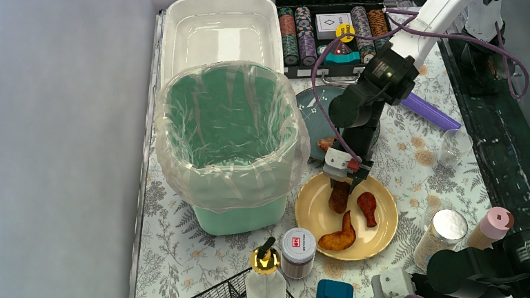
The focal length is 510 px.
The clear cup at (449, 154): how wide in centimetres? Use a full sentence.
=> The breadth of the clear cup at (449, 154) is about 5.7 centimeters.
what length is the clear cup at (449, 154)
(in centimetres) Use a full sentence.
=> The longest side of the clear cup at (449, 154) is approximately 8.2 centimeters.
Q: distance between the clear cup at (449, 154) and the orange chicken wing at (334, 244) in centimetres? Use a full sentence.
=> The actual distance between the clear cup at (449, 154) and the orange chicken wing at (334, 244) is close to 30.9 centimeters.
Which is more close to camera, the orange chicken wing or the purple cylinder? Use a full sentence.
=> Of the orange chicken wing and the purple cylinder, the shallower in depth is the orange chicken wing.
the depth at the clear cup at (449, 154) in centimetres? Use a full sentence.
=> Along the camera's viewing axis, the clear cup at (449, 154) is 103.5 centimeters out.
